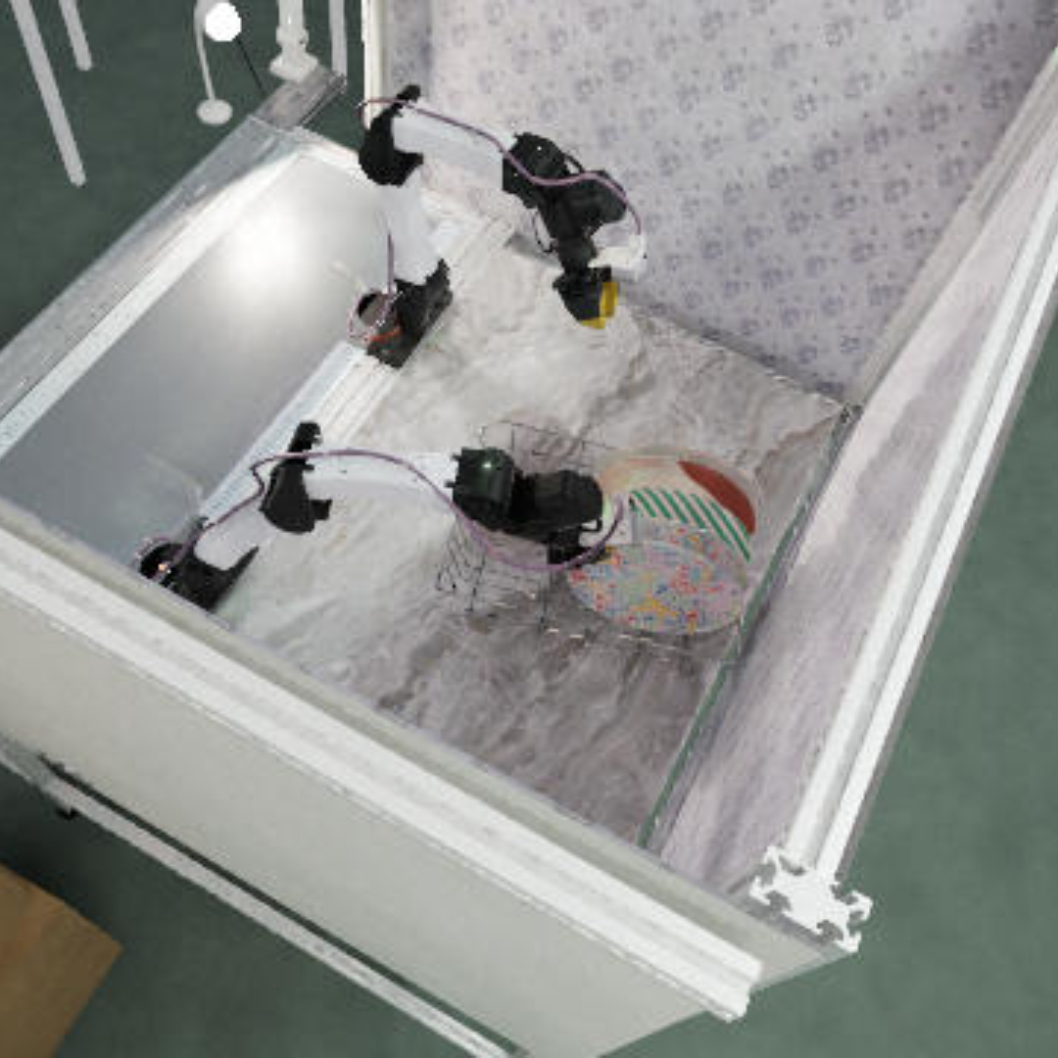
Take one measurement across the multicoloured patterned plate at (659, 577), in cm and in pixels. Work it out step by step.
Real size ≈ 25.1 cm
Edge pixels: (567, 577), (743, 595)
Size in pixels = √((743 - 567)² + (595 - 577)²) = 177 px
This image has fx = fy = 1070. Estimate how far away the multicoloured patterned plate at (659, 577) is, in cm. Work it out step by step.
Distance = focal length × real size / size in pixels = 1070 × 25.1 / 177 = 151.7 cm
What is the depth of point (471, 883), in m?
0.806
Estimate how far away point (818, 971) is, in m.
2.191
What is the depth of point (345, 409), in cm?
183.4
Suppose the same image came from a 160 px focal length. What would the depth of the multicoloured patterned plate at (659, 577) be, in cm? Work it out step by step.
Distance = focal length × real size / size in pixels = 160 × 25.1 / 177 = 22.7 cm
